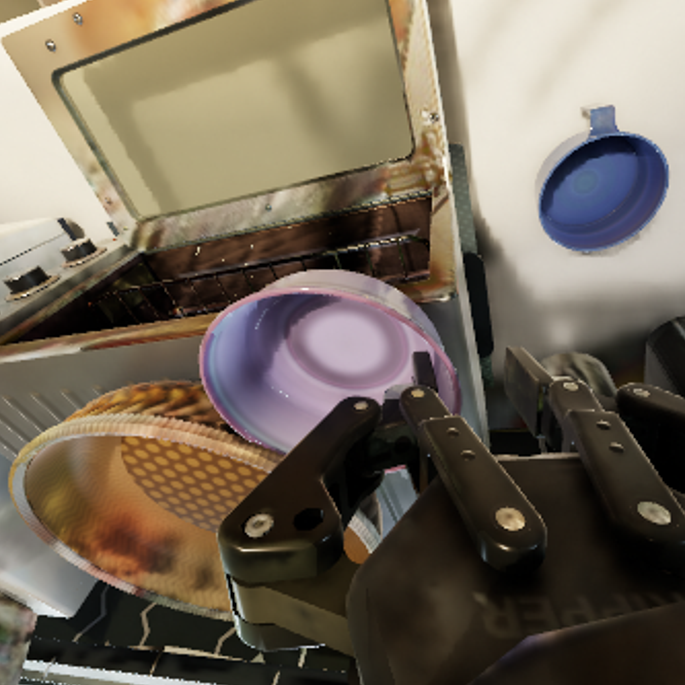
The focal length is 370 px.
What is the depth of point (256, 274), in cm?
41.1
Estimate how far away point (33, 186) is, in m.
0.459
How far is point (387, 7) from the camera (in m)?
0.269
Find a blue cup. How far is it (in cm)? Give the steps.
Pixel: (632, 175)
Edges: (551, 151), (650, 219)
Apparent span = √((650 − 551)² + (219 − 151)²) = 120 px
Actual span ≈ 11.2 cm
Depth = focal length × actual span / apparent span = 370 × 11.2 / 120 = 34.5 cm
